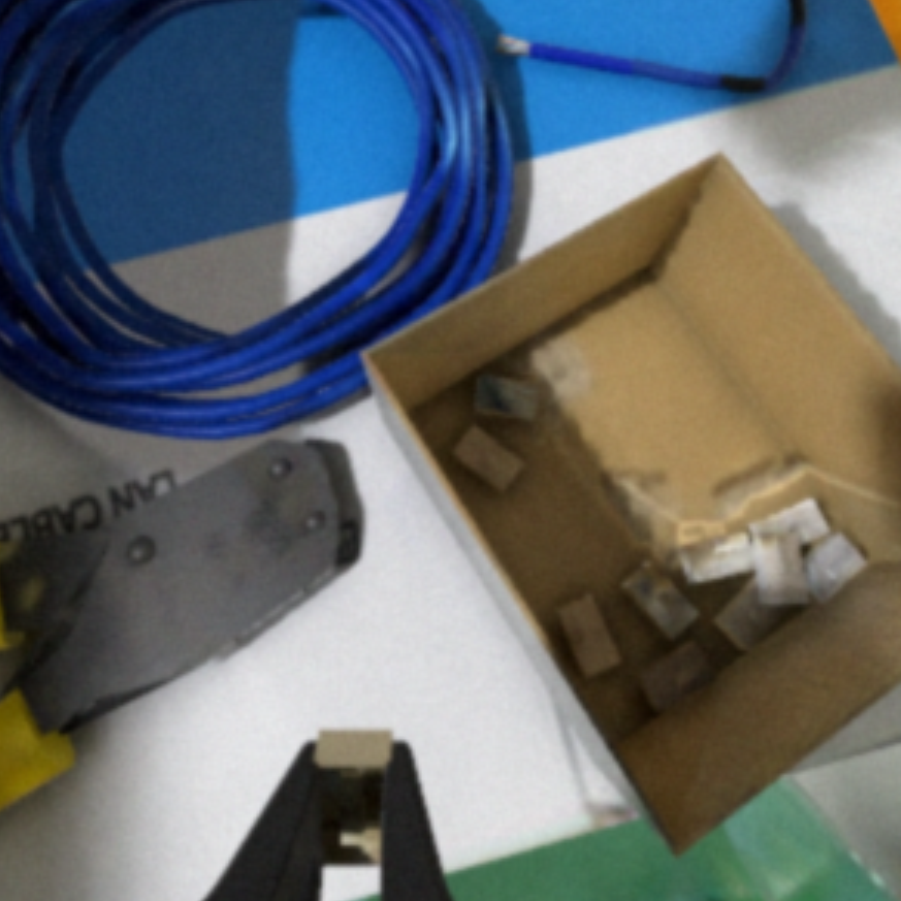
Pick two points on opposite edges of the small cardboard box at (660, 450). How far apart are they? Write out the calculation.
Real size ≈ 13.4 cm
Edges: (517, 266), (865, 712)
Size in pixels = √((865 - 517)² + (712 - 266)²) = 566 px
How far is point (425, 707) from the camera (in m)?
0.239
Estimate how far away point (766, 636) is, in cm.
24.1
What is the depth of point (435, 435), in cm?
26.0
